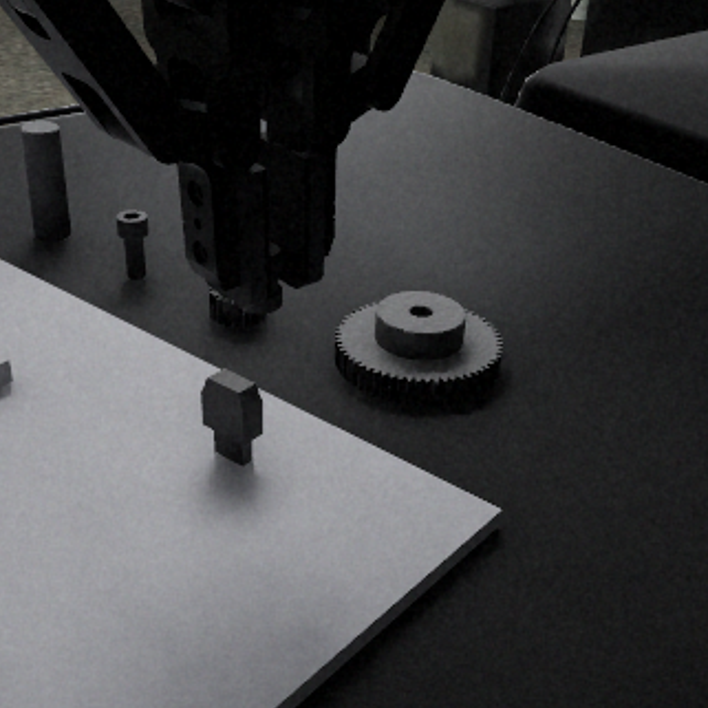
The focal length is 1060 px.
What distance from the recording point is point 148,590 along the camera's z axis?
0.277 metres

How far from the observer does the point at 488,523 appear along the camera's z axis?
0.306m

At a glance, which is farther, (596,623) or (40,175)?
(40,175)

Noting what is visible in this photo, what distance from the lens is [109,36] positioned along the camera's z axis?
21.6 centimetres

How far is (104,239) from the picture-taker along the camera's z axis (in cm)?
47.6

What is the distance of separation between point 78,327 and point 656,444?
212mm

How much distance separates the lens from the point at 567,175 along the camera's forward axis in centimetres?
57.2

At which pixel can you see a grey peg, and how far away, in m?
[49, 151], 0.453 m

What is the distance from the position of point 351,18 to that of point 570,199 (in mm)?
313

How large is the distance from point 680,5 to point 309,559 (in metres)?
1.239

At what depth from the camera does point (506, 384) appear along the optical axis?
0.383 m

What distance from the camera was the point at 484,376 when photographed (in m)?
0.376

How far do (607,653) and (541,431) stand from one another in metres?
0.102

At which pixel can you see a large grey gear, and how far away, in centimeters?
(406, 360), 37.6 centimeters

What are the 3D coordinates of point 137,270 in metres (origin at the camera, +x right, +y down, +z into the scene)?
(-0.088, -0.034, 0.441)

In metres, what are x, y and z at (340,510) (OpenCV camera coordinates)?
(-0.004, 0.046, 0.308)

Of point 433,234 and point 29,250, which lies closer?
point 29,250

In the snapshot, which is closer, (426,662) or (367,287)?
(426,662)

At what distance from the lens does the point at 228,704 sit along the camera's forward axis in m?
0.244
